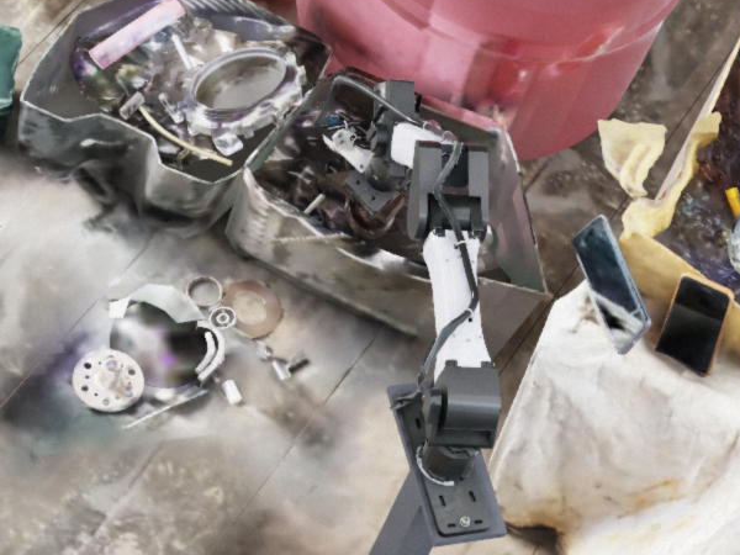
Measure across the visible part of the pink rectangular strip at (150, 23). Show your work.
Physical size ≈ 15.4 cm
Opposite edges: (95, 60), (180, 3)
Size in the image = √((180 - 95)² + (60 - 3)²) = 102 px
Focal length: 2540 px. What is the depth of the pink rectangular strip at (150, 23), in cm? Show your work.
Depth = focal length · physical size / size in the image = 2540 · 15.4 / 102 = 383.5 cm
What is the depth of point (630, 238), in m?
3.356
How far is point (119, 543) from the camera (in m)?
3.486
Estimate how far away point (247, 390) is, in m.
3.674
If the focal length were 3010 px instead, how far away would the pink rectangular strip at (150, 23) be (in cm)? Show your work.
Depth = focal length · physical size / size in the image = 3010 · 15.4 / 102 = 454.5 cm
